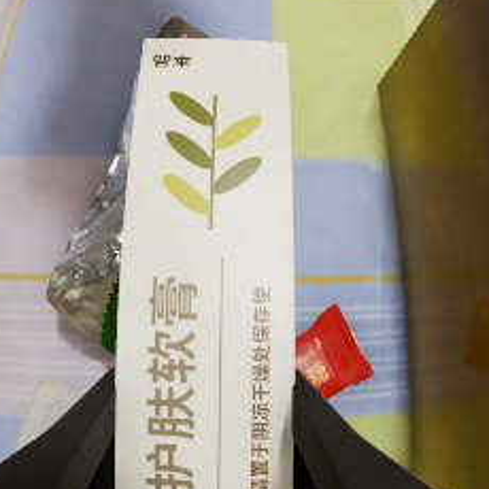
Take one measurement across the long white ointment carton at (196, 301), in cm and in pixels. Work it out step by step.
Real size: about 3.7 cm
Endpoints: (119, 301), (295, 301)
Size in pixels = 295 - 119 = 176 px
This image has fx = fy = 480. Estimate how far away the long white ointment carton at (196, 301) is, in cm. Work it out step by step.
Distance from the camera = focal length * real size / size in pixels = 480 * 3.7 / 176 = 10.1 cm
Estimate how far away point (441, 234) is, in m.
0.214
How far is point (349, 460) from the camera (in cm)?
6.7
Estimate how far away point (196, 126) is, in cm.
10.6
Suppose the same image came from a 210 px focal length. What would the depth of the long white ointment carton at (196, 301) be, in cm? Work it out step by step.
Distance from the camera = focal length * real size / size in pixels = 210 * 3.7 / 176 = 4.4 cm
